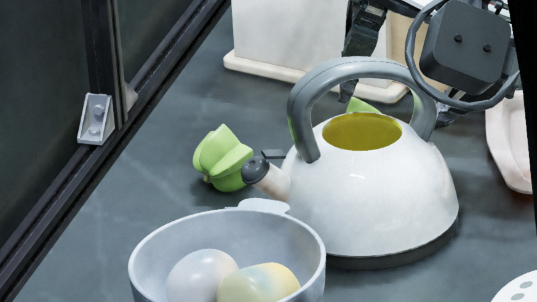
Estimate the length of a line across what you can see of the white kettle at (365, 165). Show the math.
True span ≈ 14.5 cm
Endpoints: (291, 89), (443, 246)
Span in the image = √((443 - 291)² + (246 - 89)²) = 219 px
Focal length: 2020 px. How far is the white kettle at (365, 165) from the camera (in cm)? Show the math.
Depth = focal length × true span / span in the image = 2020 × 14.5 / 219 = 133.7 cm
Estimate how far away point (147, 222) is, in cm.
138.9
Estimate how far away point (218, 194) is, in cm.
141.7
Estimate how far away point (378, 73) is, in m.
1.310
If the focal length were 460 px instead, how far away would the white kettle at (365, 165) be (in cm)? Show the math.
Depth = focal length × true span / span in the image = 460 × 14.5 / 219 = 30.5 cm
